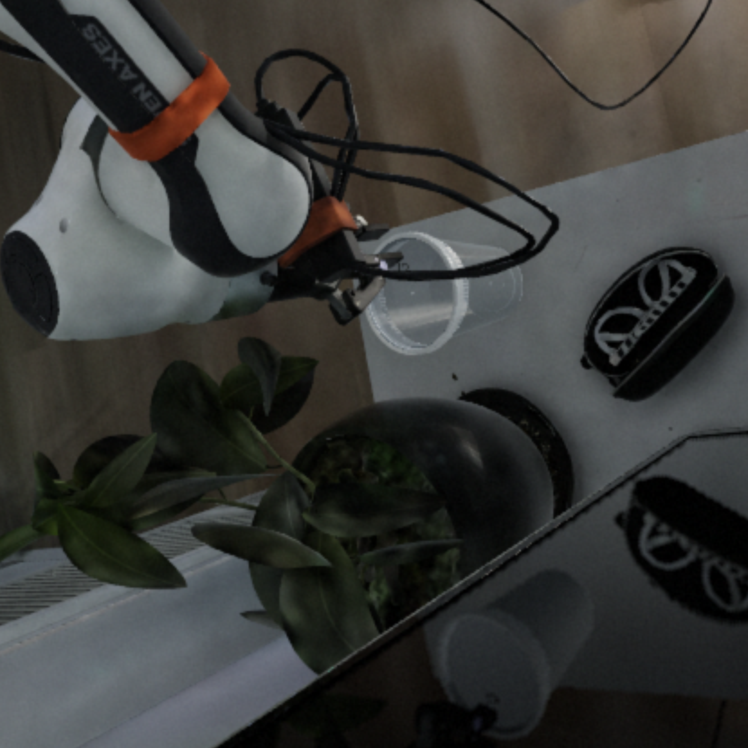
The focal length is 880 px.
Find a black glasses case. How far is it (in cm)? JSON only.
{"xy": [676, 345], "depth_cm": 77.0}
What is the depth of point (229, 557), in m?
1.28
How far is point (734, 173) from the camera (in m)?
0.81
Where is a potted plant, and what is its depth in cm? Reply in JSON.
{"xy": [330, 525], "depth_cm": 64.5}
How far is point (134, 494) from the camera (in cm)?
62.5
